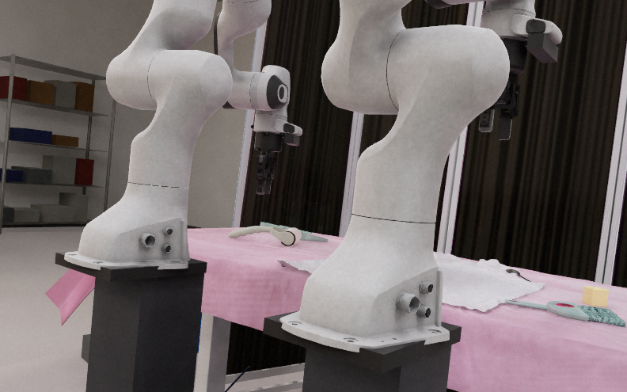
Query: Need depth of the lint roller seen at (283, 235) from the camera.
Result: 1.55 m
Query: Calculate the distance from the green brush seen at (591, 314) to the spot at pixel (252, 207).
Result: 1.33 m
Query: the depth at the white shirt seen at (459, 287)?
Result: 1.16 m
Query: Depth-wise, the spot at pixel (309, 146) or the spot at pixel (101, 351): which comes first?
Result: the spot at pixel (101, 351)
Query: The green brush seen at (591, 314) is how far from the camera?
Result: 1.00 m
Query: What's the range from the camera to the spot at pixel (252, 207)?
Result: 2.12 m
